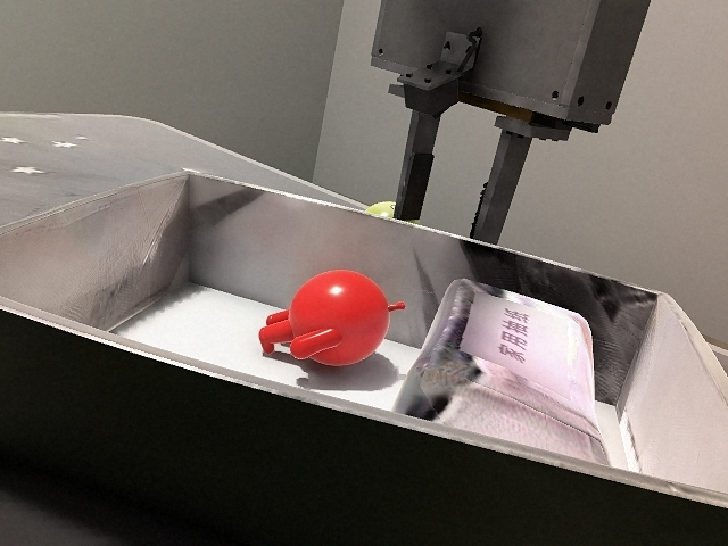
Please compare the spot at column 675, row 479 and the spot at column 644, row 294 and say which is nearer to the camera.
Options: the spot at column 644, row 294 | the spot at column 675, row 479
Answer:
the spot at column 675, row 479
Please compare the spot at column 182, row 514 and the spot at column 521, row 474 and say which is nearer to the camera.
Options: the spot at column 182, row 514 | the spot at column 521, row 474
Answer:
the spot at column 521, row 474
Please compare the spot at column 134, row 179 and the spot at column 118, row 538 and say which is nearer to the camera.
Options: the spot at column 134, row 179 | the spot at column 118, row 538
Answer:
the spot at column 118, row 538
Measure how far the spot at column 182, row 514 and the spot at column 118, row 538 are from each other.
Options: 0.8 in | 0.4 in
Answer:
0.8 in
I need the actual distance from the spot at column 469, row 364 to the spot at column 675, row 479, not the on-screen one.
Options: 8.8 in | 3.8 in | 5.8 in
Answer:
3.8 in
What's the length of the vector from the spot at column 134, row 179 to the spot at column 521, row 474?
Options: 9.4 in | 20.1 in
Answer:
20.1 in
From the camera, how far is the spot at column 469, row 364?
Options: 16.3 in | 9.4 in | 3.2 in | 5.5 in
Answer:
9.4 in
